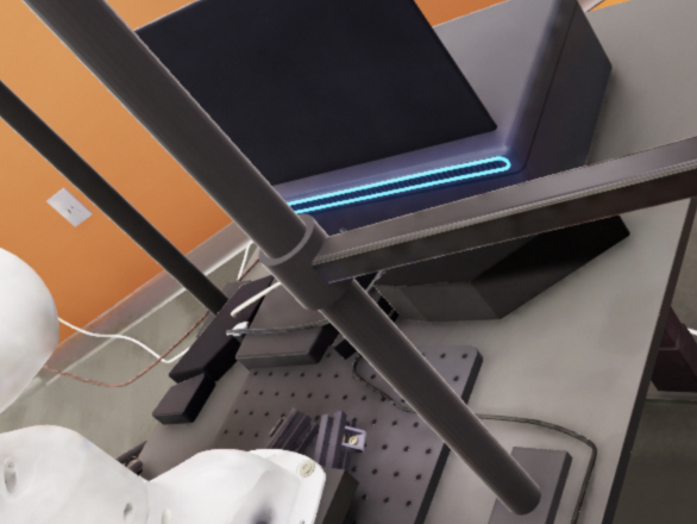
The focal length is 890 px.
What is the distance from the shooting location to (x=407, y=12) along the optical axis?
0.758 meters

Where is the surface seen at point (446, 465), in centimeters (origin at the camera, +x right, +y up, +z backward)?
(8.6, -17.9, -78.2)

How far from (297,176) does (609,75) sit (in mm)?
366

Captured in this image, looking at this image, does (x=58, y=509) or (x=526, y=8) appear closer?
(x=58, y=509)

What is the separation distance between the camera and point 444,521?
74.4cm

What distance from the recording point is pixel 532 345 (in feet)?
2.669

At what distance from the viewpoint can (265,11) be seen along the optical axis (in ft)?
2.668

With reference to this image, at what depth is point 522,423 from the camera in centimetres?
76.3

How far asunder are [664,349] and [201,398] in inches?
29.74

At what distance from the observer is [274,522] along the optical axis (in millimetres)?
741

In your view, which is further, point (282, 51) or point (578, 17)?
point (578, 17)

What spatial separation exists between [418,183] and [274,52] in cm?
18.9

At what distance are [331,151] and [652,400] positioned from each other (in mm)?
851

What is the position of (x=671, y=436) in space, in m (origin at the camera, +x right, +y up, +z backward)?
(0.553, -0.298, -1.524)

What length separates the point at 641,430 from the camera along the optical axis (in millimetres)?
1564

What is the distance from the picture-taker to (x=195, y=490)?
2.335 ft

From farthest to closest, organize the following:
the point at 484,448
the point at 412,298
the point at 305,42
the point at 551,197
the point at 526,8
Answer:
the point at 526,8, the point at 412,298, the point at 305,42, the point at 484,448, the point at 551,197

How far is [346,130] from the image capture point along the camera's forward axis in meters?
0.905

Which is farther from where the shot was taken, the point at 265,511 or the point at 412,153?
the point at 412,153

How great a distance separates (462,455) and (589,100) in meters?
0.468

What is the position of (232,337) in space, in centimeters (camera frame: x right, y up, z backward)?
(-13.9, -9.0, -105.9)

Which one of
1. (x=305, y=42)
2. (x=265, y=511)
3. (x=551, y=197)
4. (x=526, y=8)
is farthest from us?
(x=526, y=8)

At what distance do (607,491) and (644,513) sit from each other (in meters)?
0.872
